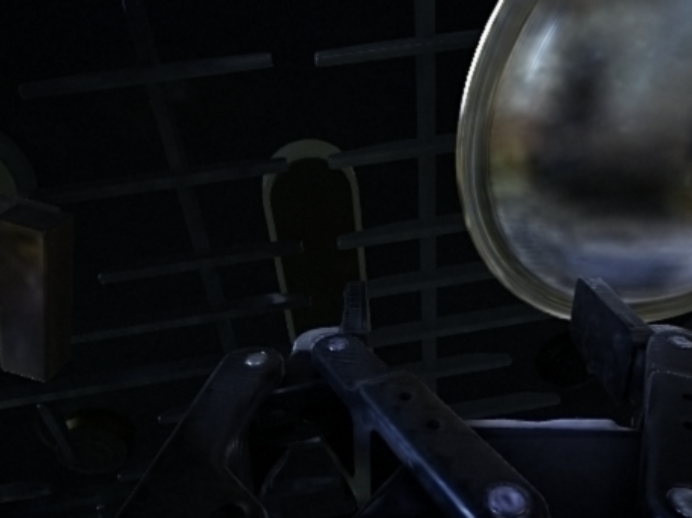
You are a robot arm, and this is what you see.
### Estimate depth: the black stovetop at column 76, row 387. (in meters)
0.372 m

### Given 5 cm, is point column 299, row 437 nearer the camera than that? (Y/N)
N

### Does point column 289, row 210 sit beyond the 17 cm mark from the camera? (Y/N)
Y

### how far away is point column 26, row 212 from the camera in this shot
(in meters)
0.204 m

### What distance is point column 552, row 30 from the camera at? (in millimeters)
237 mm

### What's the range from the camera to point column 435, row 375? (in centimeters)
41.0 cm

